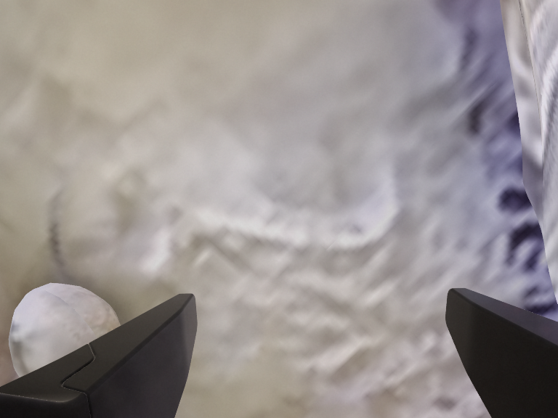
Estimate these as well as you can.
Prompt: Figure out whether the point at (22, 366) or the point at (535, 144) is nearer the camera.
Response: The point at (535, 144)

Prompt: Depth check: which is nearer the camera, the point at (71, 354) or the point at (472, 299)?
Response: The point at (71, 354)

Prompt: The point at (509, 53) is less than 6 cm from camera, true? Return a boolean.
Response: False

